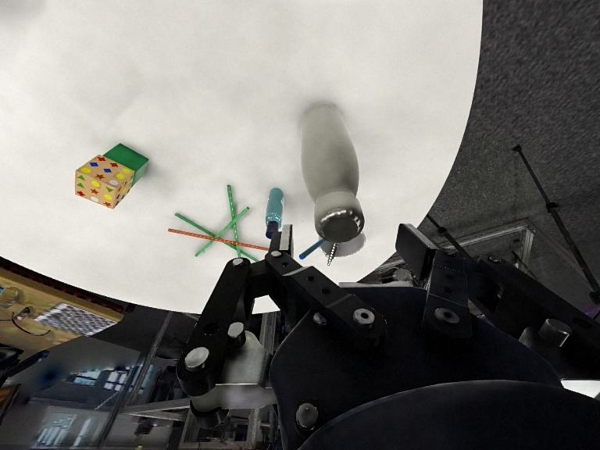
The depth at the green cube at (125, 155) is 0.390 m.
In this image, the depth of the small teal bottle at (276, 213) is roughly 0.406 m.
Of the point at (307, 376) and the grey bottle at (326, 173), the one nearer the lens is the point at (307, 376).
The camera is separated from the point at (508, 116) by 1.054 m.
The point at (538, 45) is at a depth of 0.871 m.
